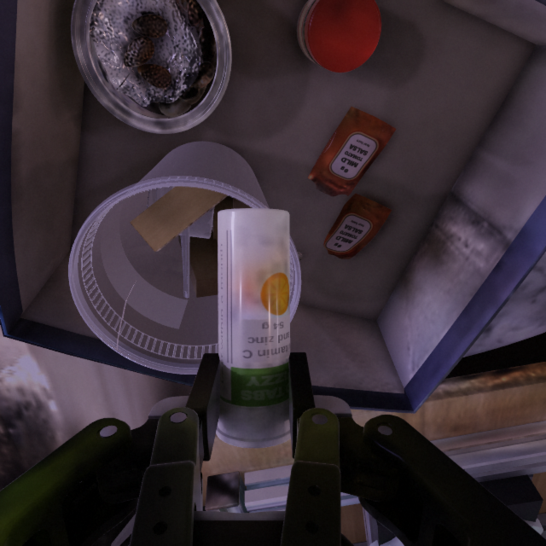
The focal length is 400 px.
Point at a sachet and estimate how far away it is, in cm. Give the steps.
Location: (339, 241)
Edges: (339, 258), (372, 200)
Size in the image = sqrt((372 - 339)^2 + (258 - 200)^2) = 67 px
Real size: about 6.2 cm
Depth = focal length * real size / size in the image = 400 * 6.2 / 67 = 37.0 cm
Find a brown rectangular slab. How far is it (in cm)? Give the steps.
Location: (158, 219)
Edges: (166, 193), (191, 225)
Size in the image = sqrt((191 - 166)^2 + (225 - 193)^2) = 41 px
Real size: about 2.6 cm
Depth = focal length * real size / size in the image = 400 * 2.6 / 41 = 25.4 cm
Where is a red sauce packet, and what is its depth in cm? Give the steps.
Location: (349, 169)
Edges: (325, 192), (374, 116)
Size in the image = sqrt((374 - 325)^2 + (192 - 116)^2) = 90 px
Real size: about 6.9 cm
Depth = focal length * real size / size in the image = 400 * 6.9 / 90 = 30.7 cm
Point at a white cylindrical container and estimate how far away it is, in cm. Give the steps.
Location: (265, 300)
Edges: (253, 208), (253, 406)
Size in the image = 406 - 208 = 198 px
Real size: about 7.3 cm
Depth = focal length * real size / size in the image = 400 * 7.3 / 198 = 14.7 cm
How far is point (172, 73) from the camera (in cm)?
25.3
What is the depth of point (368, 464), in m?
0.113
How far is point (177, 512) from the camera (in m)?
0.085
